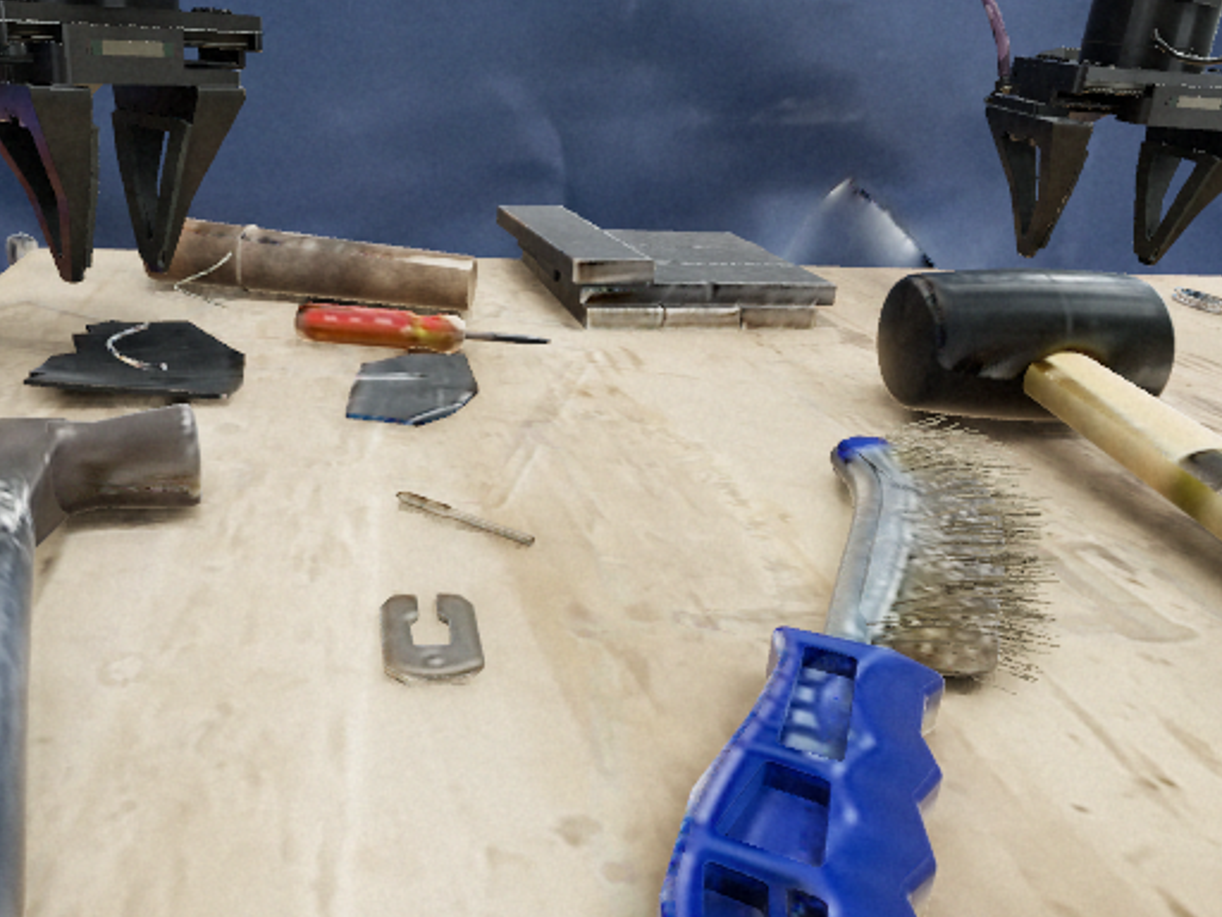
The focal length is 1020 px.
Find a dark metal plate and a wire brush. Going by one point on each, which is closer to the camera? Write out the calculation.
Dark metal plate: pixel (695, 280), depth: about 52.4 cm
Wire brush: pixel (826, 772), depth: about 19.2 cm
Compare the depths: 19.2 < 52.4
Closer: wire brush
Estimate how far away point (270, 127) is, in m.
0.652
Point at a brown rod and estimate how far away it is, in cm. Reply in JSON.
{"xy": [204, 249], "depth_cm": 52.4}
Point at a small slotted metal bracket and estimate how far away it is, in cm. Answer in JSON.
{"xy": [464, 638], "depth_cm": 24.7}
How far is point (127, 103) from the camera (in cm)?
41.3
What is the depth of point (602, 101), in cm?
67.8
